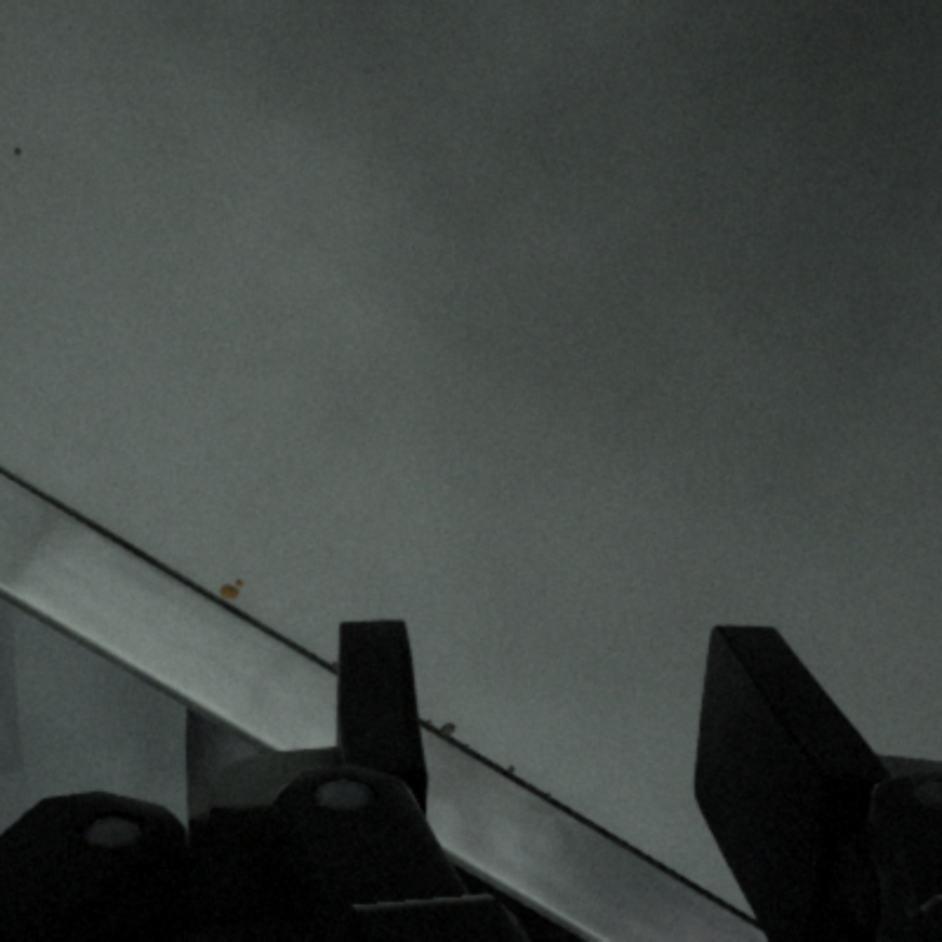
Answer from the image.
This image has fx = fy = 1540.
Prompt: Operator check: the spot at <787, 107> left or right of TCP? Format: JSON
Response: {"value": "right"}

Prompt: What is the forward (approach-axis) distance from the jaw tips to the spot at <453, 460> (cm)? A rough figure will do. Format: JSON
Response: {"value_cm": 6}

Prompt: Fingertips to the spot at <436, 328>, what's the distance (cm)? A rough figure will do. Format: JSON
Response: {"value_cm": 7}

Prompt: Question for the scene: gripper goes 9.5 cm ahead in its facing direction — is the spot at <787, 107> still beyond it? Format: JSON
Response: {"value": false}

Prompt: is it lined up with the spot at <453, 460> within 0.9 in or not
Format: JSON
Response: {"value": true}

